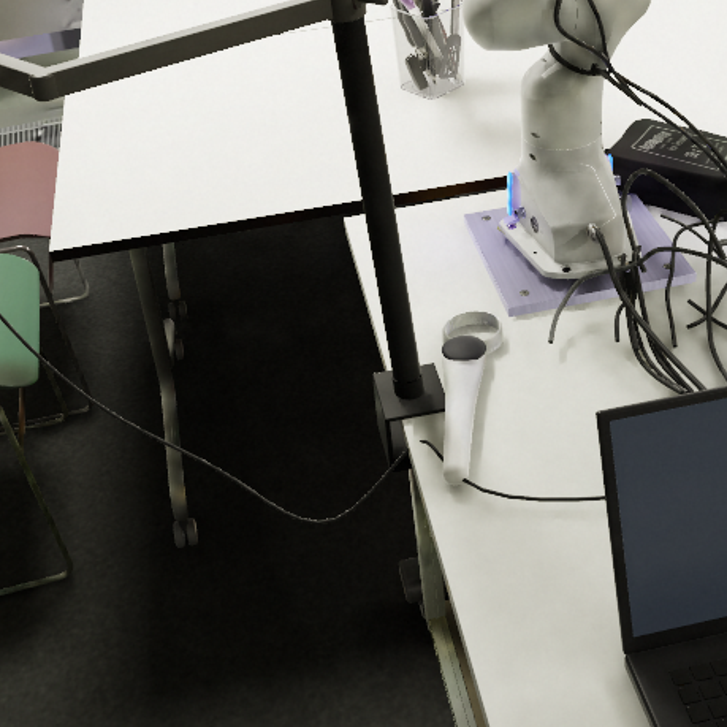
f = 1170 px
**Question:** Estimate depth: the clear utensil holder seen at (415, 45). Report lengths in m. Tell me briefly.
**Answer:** It's about 2.06 m away.

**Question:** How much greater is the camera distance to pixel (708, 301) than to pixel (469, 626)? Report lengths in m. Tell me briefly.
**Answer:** Pixel (708, 301) sits 0.31 m further back.

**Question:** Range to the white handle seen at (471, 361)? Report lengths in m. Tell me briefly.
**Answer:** It's 1.43 m away.

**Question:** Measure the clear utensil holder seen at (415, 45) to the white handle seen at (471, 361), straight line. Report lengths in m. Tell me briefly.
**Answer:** The distance is about 0.85 m.

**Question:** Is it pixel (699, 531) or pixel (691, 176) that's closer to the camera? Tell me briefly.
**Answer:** Pretty sure it's pixel (699, 531).

